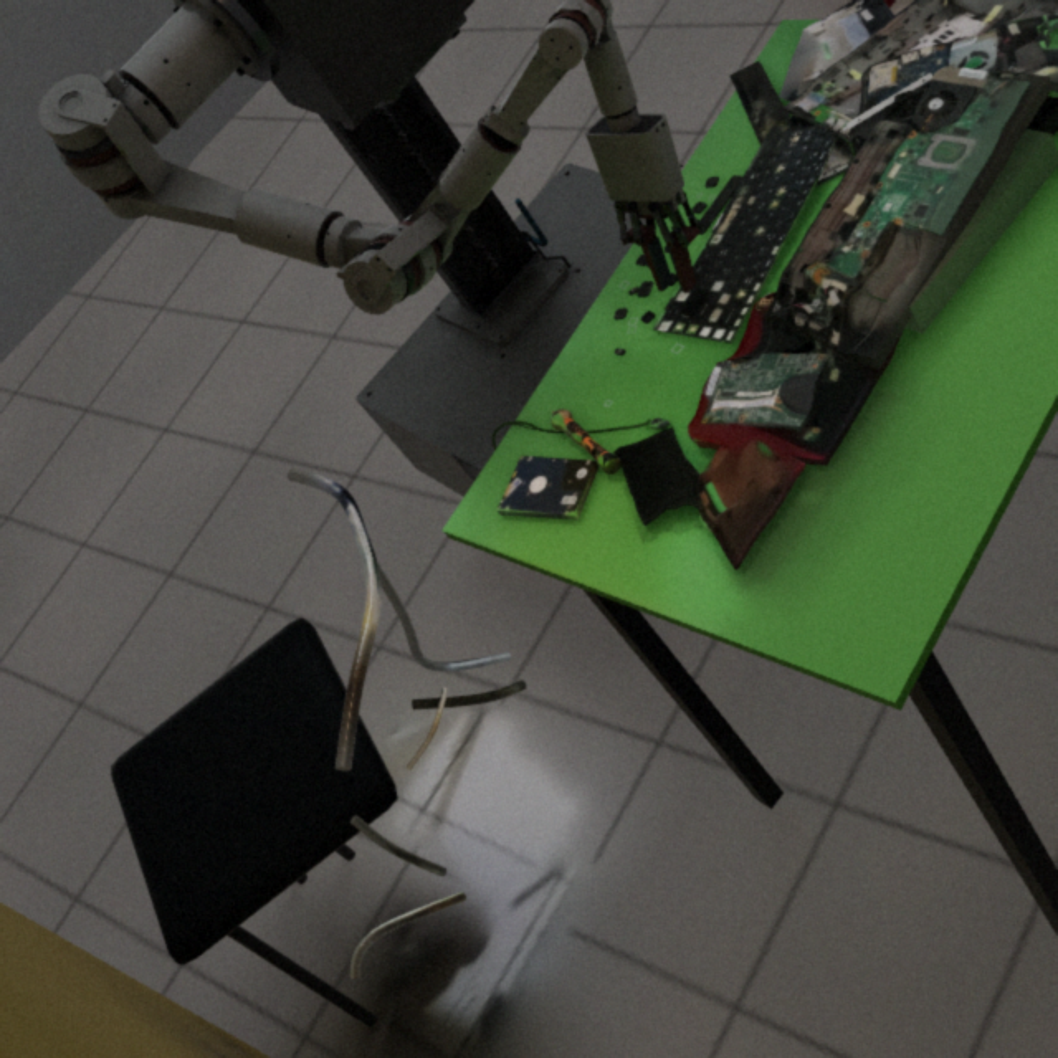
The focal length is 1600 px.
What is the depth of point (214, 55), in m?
1.876
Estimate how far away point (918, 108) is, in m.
1.709
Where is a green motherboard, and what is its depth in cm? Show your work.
Pixel: (944, 179)
Endpoints: (813, 335), (1051, 40)
Span in the image = sqrt((1051 - 813)^2 + (335 - 40)^2) = 379 px
Physical span ≈ 40.9 cm
Depth = focal length * physical span / span in the image = 1600 * 40.9 / 379 = 172.7 cm
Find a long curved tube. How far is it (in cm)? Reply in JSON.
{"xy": [376, 595], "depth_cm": 189.6}
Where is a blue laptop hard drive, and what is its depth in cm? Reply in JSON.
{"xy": [538, 483], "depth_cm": 174.9}
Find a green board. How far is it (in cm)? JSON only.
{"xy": [794, 390], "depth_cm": 162.5}
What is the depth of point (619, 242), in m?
2.566
